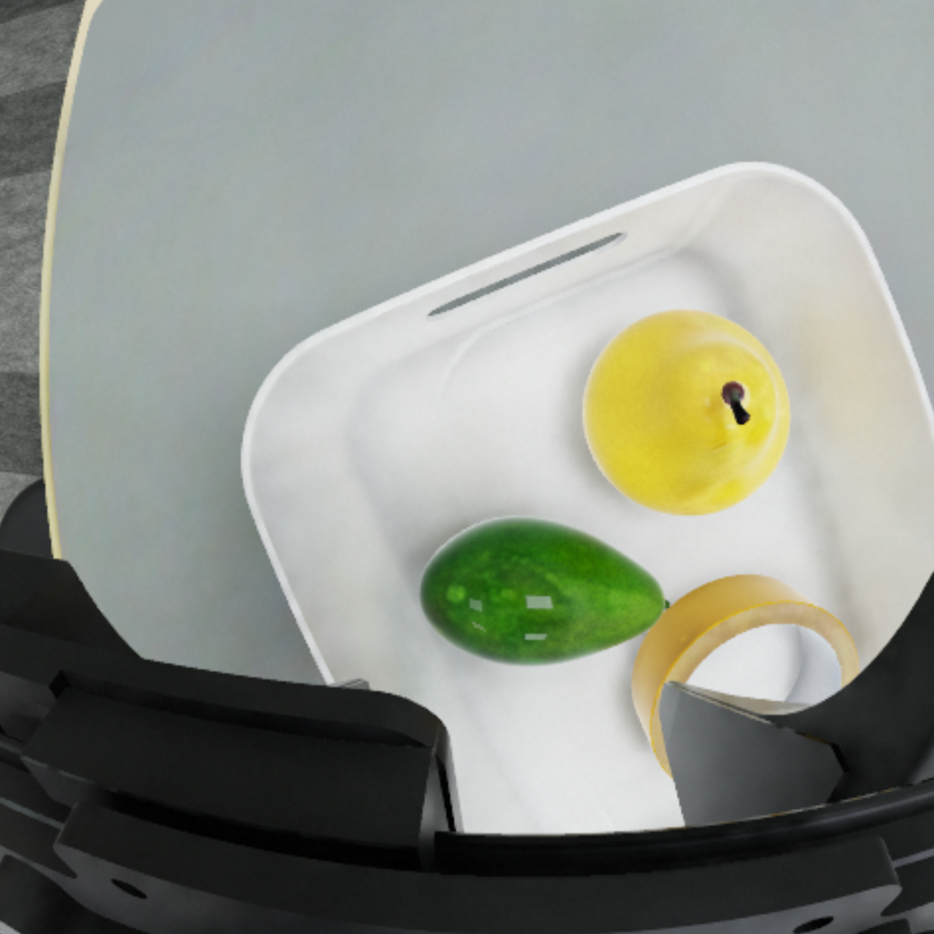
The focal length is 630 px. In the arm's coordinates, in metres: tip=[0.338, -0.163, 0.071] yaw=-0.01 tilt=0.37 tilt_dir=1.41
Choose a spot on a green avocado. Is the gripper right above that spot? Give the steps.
Green avocado: at (512, 599)
Spot straight below the gripper: (509, 620)
Error right in the image: about 0.001 m
Error up in the image: about 0.007 m
Image right, in the arm's axes = (cos(yaw), sin(yaw)) = (cos(-0.01), sin(-0.01)) = (1.000, -0.010)
Image up, in the arm's axes = (-sin(yaw), cos(yaw)) = (0.010, 1.000)
Move = error right * image right + error up * image up = 0.001 * (1.000, -0.010) + 0.007 * (0.010, 1.000) = (0.001, 0.007) m
Goal = tip + move = (0.338, -0.163) + (0.001, 0.007) = (0.339, -0.156) m
Length of the move = sqrt(0.001^2 + 0.007^2) = 0.007 m
Lined up (within 0.02 m)? 0.007 < 0.02, so yes
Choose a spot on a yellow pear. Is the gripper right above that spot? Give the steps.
Yellow pear: at (694, 386)
Spot straight below the gripper: (509, 620)
Error right in the image: about 0.051 m
Error up in the image: about 0.079 m
Image right, in the arm's axes = (cos(yaw), sin(yaw)) = (cos(-0.01), sin(-0.01)) = (1.000, -0.010)
Image up, in the arm's axes = (-sin(yaw), cos(yaw)) = (0.010, 1.000)
Move = error right * image right + error up * image up = 0.051 * (1.000, -0.010) + 0.079 * (0.010, 1.000) = (0.052, 0.078) m
Goal = tip + move = (0.338, -0.163) + (0.052, 0.078) = (0.390, -0.085) m
Length of the move = sqrt(0.052^2 + 0.078^2) = 0.094 m
Lined up (within 0.02 m)? 0.094 >= 0.02, so no
